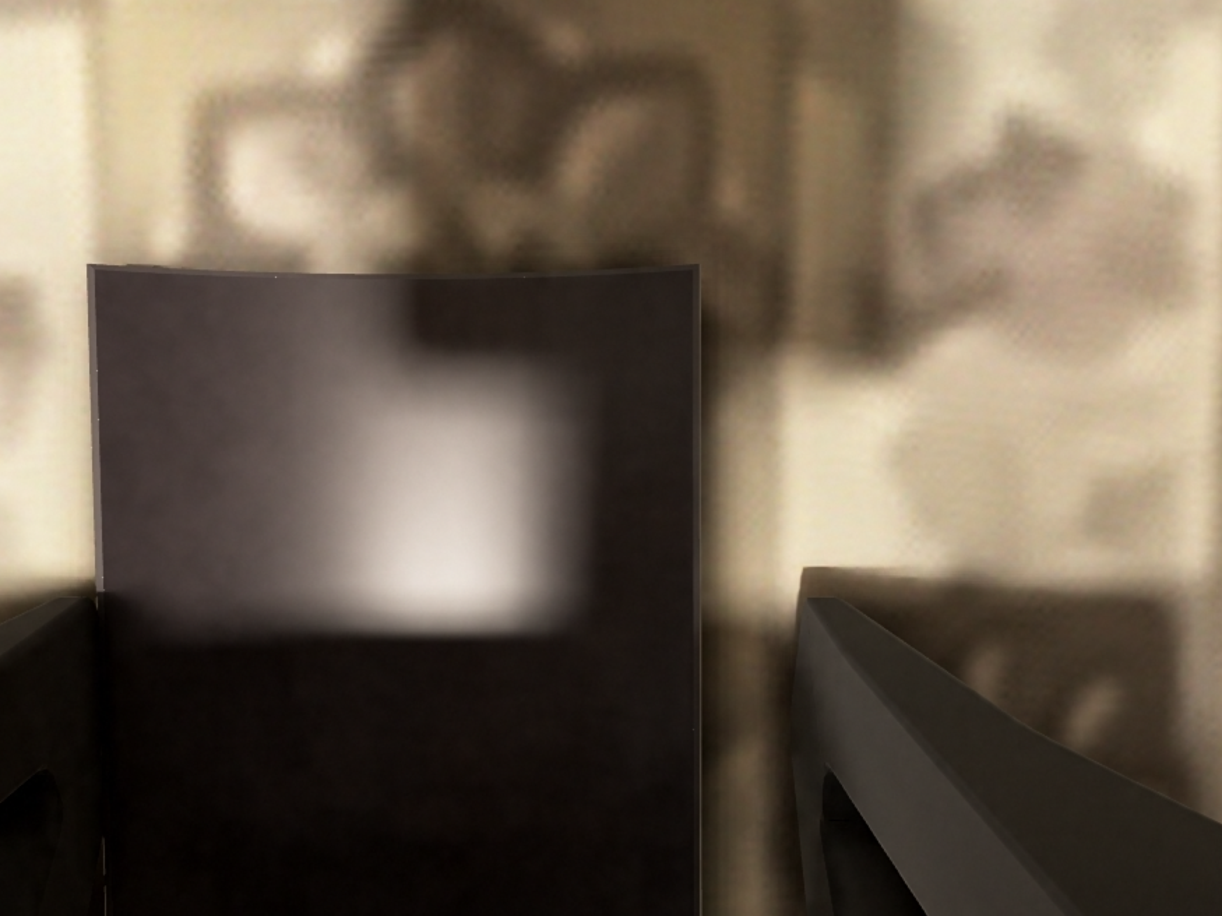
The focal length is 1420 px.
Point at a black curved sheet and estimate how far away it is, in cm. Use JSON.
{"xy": [464, 912], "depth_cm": 12.2}
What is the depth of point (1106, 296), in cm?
12.1
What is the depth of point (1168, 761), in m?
0.124
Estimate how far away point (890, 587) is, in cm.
12.3
